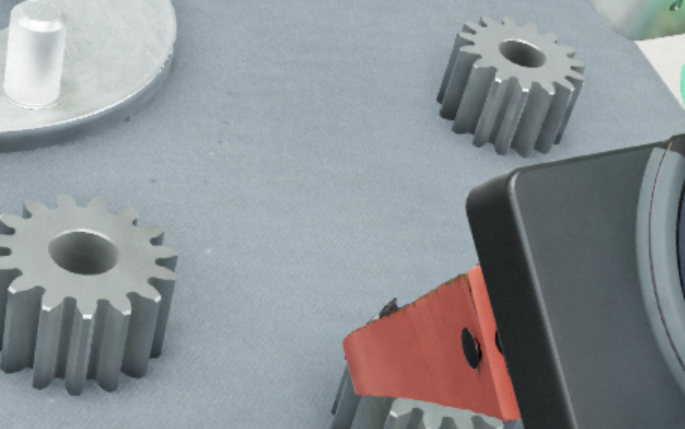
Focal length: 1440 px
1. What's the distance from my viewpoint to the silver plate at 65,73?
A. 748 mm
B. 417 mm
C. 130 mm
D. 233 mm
B
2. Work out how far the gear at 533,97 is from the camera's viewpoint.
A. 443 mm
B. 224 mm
A
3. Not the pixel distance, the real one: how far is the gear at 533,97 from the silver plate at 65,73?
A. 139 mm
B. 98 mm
A
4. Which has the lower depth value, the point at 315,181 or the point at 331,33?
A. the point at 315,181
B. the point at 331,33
A
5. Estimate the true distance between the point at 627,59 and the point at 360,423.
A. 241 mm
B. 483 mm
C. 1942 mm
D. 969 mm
A
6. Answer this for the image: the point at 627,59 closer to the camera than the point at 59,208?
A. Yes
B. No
B
